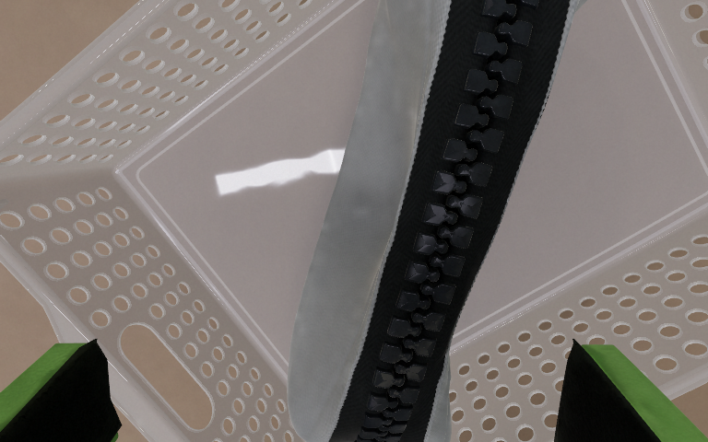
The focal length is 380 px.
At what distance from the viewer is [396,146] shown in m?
0.150

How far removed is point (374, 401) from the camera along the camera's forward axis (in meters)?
0.112

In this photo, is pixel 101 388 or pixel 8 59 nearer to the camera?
pixel 101 388

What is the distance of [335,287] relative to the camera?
0.511ft

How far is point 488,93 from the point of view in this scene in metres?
0.098

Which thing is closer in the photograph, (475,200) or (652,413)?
(652,413)

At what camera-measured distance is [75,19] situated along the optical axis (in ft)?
0.595

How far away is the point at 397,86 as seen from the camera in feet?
0.462

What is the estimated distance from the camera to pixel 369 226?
6.30 inches

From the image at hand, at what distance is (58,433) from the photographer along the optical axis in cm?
5.8

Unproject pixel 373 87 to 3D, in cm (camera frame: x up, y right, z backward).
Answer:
(5.8, 0.9, -16.2)

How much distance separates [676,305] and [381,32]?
21.6 cm

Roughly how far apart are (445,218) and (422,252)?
0.011 m

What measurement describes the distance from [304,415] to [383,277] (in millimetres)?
74

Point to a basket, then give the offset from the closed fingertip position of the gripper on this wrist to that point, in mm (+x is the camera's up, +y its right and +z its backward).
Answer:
(214, 215), offset (30, -71, -114)

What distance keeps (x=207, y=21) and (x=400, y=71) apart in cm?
10.7

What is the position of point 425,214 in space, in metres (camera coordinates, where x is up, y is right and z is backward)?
(0.002, 0.019, -0.099)

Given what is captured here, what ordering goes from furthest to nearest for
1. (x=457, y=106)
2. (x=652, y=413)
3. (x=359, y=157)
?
(x=359, y=157), (x=457, y=106), (x=652, y=413)
